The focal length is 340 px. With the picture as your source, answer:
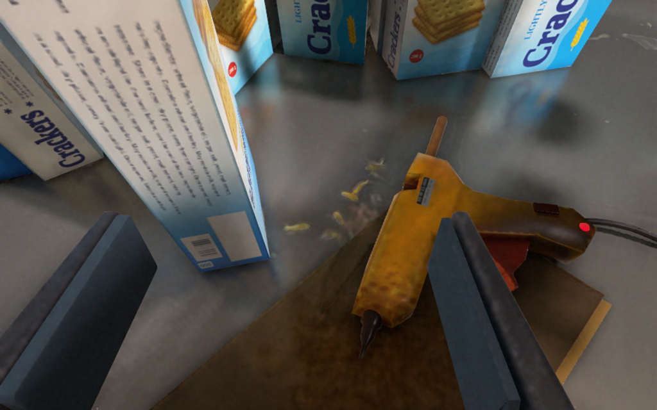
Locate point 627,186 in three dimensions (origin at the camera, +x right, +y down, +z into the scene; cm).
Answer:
(28.0, -1.8, 31.8)

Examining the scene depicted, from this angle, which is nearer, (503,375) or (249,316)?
(503,375)

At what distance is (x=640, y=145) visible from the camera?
34.7 centimetres

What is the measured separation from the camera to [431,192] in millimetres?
275

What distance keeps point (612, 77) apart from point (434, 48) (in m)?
0.227

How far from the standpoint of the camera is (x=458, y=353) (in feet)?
0.244

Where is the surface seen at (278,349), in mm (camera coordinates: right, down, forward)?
(-35, 100, 235)

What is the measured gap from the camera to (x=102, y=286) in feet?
0.246

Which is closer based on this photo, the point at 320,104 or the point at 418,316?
the point at 418,316

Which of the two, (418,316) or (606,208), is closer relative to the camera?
(418,316)

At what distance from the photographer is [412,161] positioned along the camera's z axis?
343 millimetres

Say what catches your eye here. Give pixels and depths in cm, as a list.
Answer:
- cracker box (167, 114): 15.0 cm
- glue gun cord (625, 226): 27.6 cm
- yellow glue gun (384, 305): 22.6 cm

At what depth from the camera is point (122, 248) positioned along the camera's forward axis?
0.082 m

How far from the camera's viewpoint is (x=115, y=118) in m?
0.146

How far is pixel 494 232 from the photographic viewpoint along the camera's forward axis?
0.259m

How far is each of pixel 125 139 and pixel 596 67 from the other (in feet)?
1.737

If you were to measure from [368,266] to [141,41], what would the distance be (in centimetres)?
18.5

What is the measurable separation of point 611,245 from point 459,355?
11.59 inches
